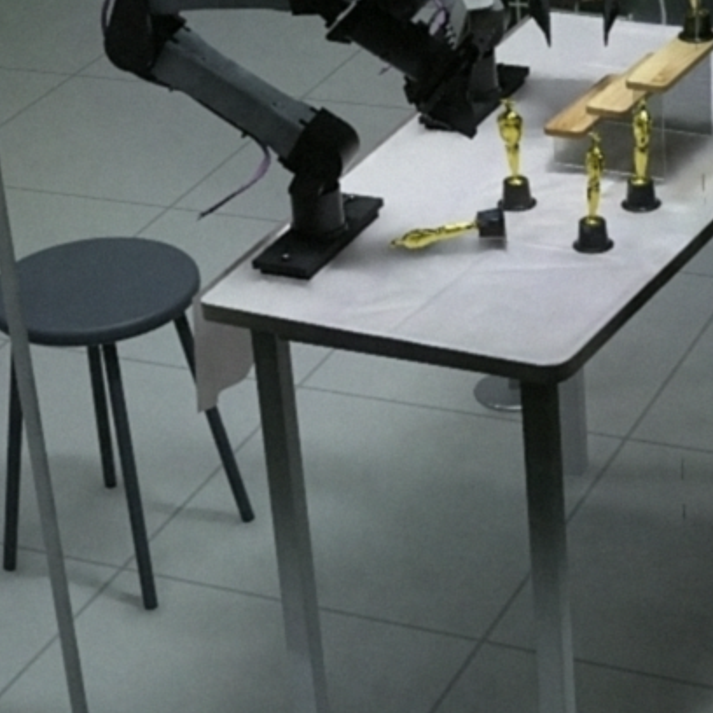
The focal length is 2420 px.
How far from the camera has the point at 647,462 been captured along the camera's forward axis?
387.8cm

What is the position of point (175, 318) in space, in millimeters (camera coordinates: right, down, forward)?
(-271, -56, 3626)

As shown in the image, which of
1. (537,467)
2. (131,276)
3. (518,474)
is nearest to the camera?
(537,467)

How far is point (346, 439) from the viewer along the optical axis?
13.197 feet

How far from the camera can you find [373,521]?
378.9 cm

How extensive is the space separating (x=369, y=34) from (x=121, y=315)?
33.03 inches

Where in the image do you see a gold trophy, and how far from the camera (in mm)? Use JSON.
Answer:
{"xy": [491, 221], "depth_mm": 2895}

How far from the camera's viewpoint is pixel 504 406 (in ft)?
13.302

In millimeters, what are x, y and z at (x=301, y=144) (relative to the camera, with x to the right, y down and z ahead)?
(-65, -252, 2862)

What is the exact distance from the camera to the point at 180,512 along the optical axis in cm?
385.9

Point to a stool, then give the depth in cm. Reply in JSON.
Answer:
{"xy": [124, 303], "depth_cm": 349.9}

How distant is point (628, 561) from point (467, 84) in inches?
41.75

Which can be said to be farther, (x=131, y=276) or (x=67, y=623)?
(x=131, y=276)

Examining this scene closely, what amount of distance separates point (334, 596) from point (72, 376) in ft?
2.940

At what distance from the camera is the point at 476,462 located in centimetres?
392.3

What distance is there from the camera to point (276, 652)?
3.496 metres

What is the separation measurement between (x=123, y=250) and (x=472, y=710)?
88.4cm

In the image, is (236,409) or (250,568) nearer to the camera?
(250,568)

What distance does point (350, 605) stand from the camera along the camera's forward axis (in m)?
3.587
